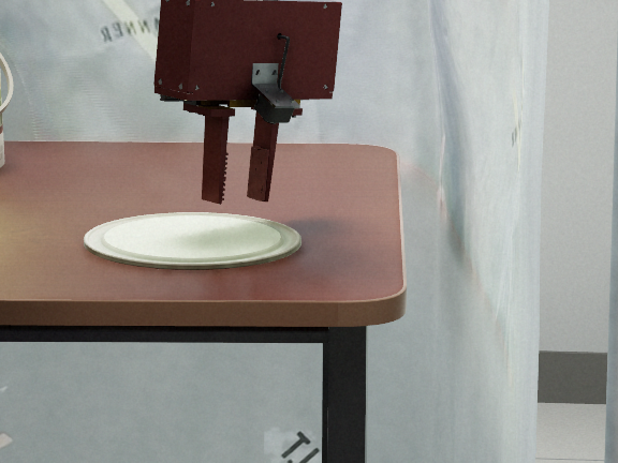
I'd like the distance from the camera to the white round disc located at (253, 235). I need it in meters. Digits only.
Answer:
2.48
Taking 3.1 meters as the threshold, is the spot at pixel (12, 270) beyond it from the camera?
Answer:
no
Tell me the distance from the viewpoint to the spot at pixel (311, 257). I need it in meters. Digits only.
Answer:
2.43
Need depth of the spot at pixel (275, 92) from the camera. I need it in meters. Digits only.
Answer:
2.46
Guess how far the spot at pixel (395, 264) is from the lens. I need it in meters. Digits only.
Answer:
2.42
Compare the depth of the spot at pixel (343, 154) and the spot at pixel (11, 271). Which is farther?
Answer:
spot at pixel (343, 154)
Tell me how far into the scene the spot at pixel (559, 457) sits, measured from the camera. I need it in meters. Digits only.
Answer:
4.32
Using depth, how far is the spot at pixel (12, 270) from the white round disc located at (253, 235), in meters? Digits only.
Answer:
0.22
